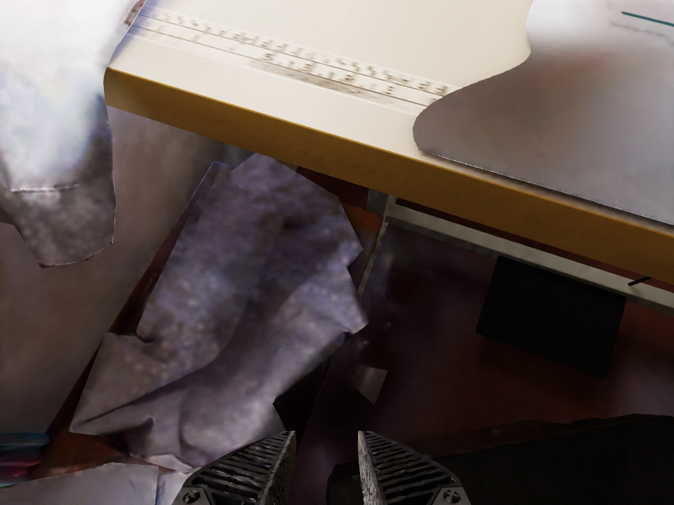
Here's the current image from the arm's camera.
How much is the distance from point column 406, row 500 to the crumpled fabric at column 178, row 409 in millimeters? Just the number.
404
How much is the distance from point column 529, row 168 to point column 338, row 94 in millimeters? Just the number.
111
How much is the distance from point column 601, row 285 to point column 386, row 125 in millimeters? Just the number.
869
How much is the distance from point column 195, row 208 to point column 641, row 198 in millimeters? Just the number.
527
